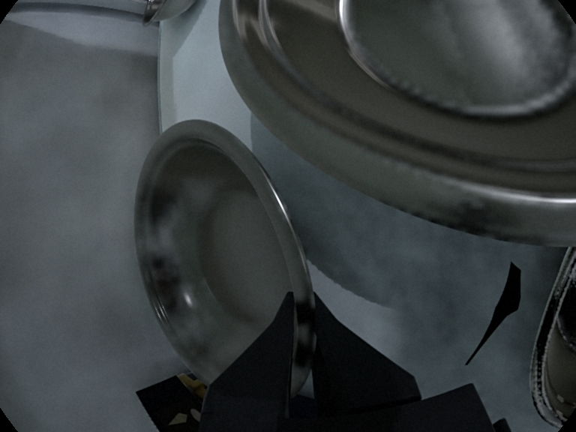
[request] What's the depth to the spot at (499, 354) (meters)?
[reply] 0.082
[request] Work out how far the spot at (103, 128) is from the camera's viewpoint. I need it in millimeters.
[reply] 271
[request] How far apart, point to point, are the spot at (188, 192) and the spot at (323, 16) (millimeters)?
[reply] 185
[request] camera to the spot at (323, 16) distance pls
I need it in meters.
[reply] 0.114
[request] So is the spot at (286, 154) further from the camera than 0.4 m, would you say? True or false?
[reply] False
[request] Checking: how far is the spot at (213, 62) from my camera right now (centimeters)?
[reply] 22.1
